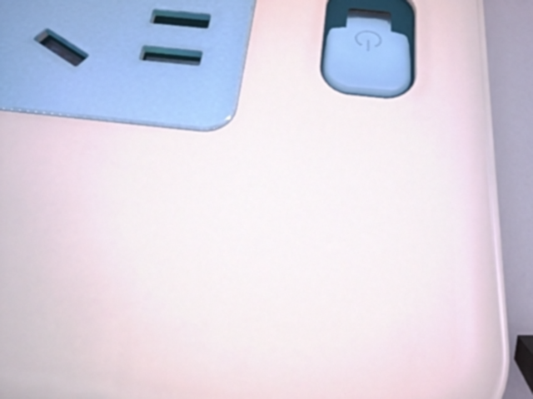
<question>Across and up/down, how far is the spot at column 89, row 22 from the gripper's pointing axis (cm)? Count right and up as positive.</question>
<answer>[-1.3, +4.3]</answer>
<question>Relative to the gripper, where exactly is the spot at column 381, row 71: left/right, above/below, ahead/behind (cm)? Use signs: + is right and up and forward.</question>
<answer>[+2.5, +3.7, +0.6]</answer>
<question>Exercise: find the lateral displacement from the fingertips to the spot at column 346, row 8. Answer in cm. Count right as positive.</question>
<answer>+2.1</answer>
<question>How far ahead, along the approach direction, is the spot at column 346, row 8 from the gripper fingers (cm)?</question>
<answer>1.5</answer>
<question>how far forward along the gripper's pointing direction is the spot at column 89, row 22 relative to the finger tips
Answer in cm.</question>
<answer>1.0</answer>
